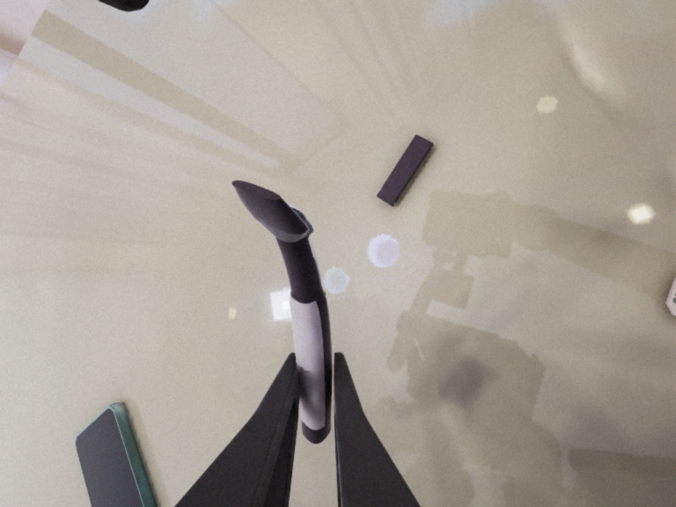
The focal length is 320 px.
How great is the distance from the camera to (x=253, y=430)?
81 millimetres

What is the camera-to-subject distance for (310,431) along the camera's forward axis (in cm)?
12.7

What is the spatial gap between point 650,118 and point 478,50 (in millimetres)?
81

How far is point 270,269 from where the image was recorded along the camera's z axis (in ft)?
0.715

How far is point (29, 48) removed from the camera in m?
0.432

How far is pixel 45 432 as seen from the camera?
353 millimetres

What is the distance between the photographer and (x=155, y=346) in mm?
272

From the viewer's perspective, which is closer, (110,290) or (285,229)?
(285,229)

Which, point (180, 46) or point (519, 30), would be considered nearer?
point (519, 30)

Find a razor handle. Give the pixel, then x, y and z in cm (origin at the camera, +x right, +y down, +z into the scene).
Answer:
(306,294), at (-0.9, 1.2, 9.0)

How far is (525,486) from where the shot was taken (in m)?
0.143

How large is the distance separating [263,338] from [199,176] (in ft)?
0.461

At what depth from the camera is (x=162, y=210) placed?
277 mm

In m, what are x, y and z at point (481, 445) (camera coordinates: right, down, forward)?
(0.069, 0.092, 0.152)

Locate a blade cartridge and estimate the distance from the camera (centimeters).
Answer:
(412, 165), 17.1 centimeters

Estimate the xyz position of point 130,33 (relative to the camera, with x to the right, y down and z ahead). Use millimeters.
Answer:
(-206, -218, 316)

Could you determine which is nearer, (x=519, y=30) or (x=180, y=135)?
(x=519, y=30)

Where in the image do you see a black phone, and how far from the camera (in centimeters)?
(103, 441), 28.3 centimeters

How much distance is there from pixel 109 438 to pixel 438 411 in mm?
289

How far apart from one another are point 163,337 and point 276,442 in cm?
22.7
